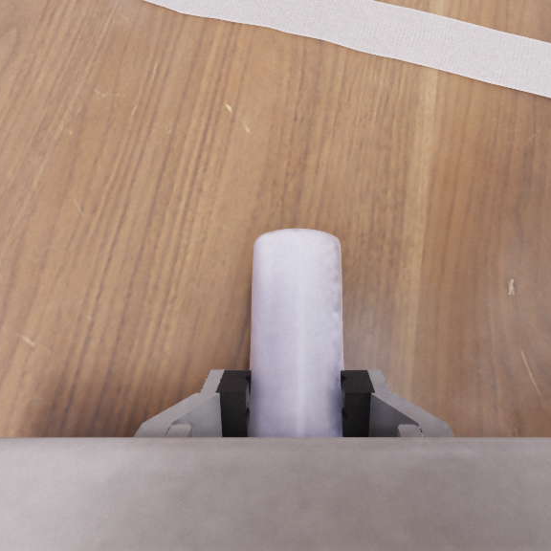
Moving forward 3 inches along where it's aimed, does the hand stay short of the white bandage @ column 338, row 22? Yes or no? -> Yes
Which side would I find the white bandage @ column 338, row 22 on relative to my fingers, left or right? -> Right
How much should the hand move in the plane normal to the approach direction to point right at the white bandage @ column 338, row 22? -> 1.0 inches to the right, 6.6 inches up
